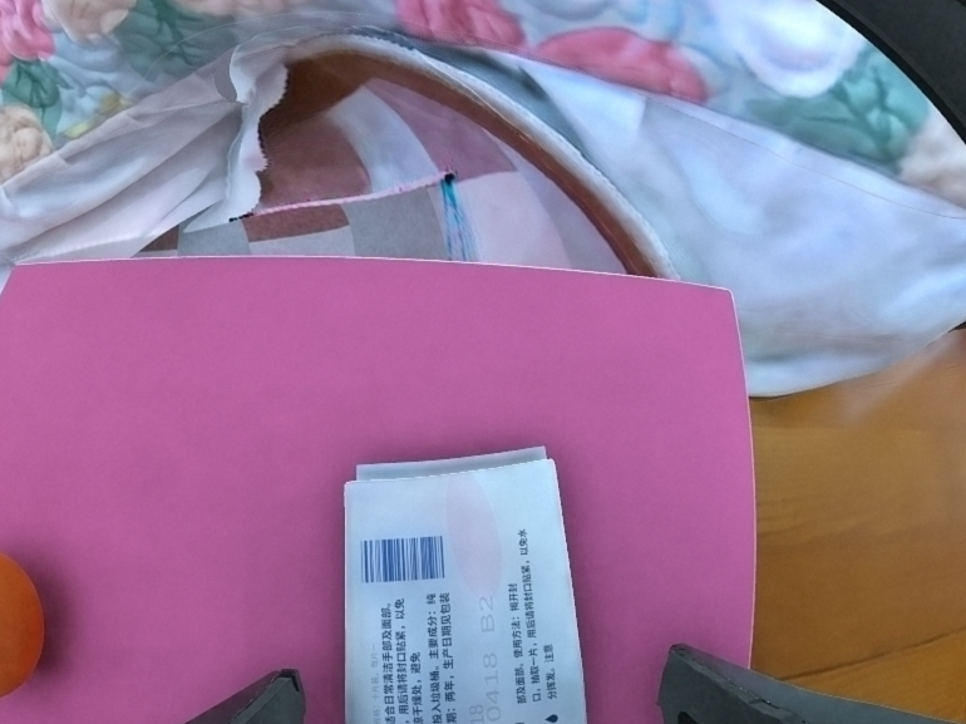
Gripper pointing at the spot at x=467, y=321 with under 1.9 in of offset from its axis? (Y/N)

N

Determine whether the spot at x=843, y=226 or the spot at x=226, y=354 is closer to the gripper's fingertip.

the spot at x=226, y=354

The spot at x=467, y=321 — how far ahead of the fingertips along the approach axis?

2.7 in

